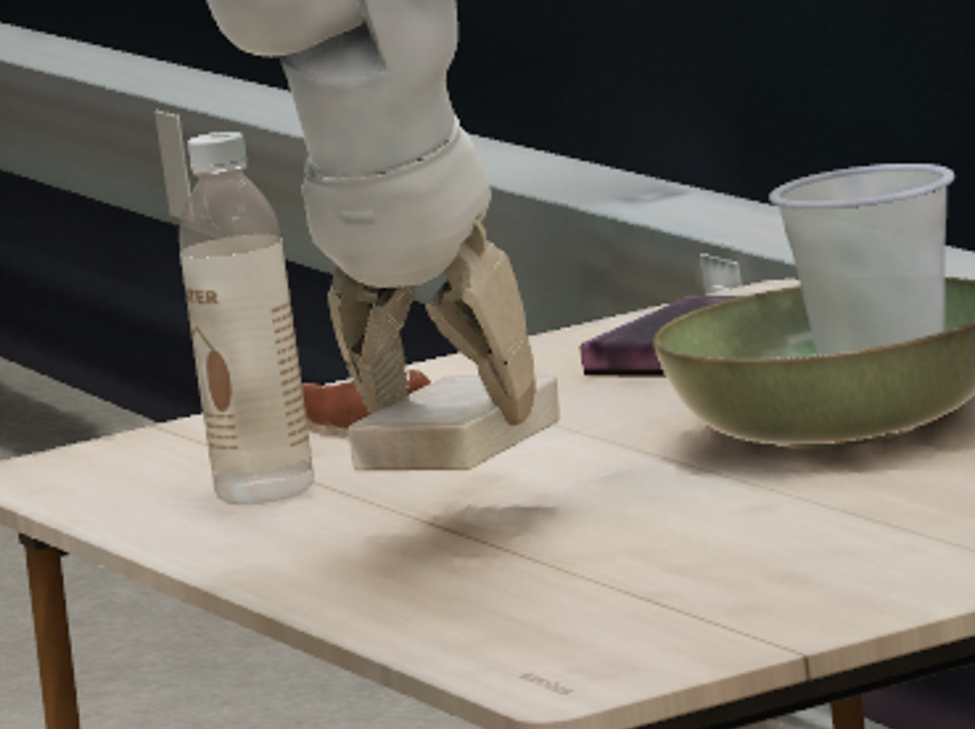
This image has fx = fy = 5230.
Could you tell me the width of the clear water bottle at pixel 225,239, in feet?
0.2 ft
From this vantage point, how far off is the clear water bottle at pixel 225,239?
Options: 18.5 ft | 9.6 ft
9.6 ft
